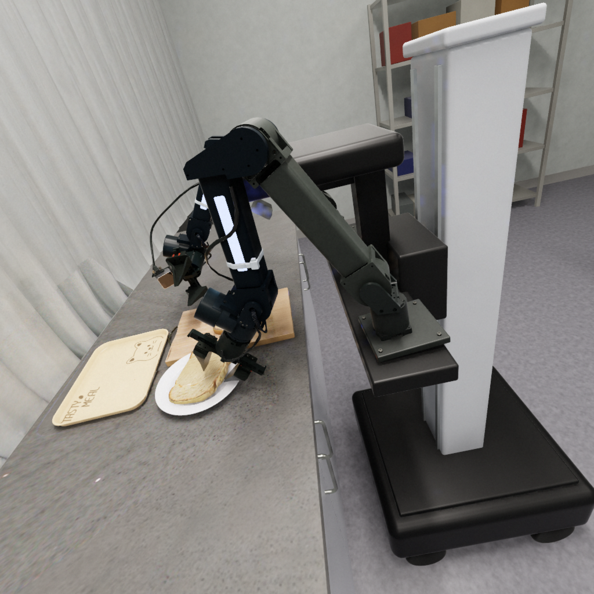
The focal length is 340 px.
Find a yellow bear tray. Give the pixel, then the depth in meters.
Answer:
[107,371], 0.895 meters

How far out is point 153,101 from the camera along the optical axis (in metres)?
1.93

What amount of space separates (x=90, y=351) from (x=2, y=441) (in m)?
0.32

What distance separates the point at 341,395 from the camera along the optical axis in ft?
5.52

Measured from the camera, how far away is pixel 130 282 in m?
1.31

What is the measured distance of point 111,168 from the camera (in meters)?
1.35

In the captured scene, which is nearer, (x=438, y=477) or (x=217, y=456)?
(x=217, y=456)

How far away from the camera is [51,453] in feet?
2.30

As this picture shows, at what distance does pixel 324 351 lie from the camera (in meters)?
1.98

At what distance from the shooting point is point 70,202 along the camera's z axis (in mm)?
1077

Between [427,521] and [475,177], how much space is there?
899mm

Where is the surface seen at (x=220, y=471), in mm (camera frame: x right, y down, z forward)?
(-131, 300, 584)

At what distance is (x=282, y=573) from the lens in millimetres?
442

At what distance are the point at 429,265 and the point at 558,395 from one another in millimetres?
1225

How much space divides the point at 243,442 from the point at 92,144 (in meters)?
1.25

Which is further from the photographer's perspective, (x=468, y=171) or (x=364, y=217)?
(x=364, y=217)

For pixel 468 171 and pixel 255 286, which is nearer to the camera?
pixel 255 286

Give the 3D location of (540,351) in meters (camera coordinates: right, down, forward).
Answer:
(1.180, 0.263, 1.647)
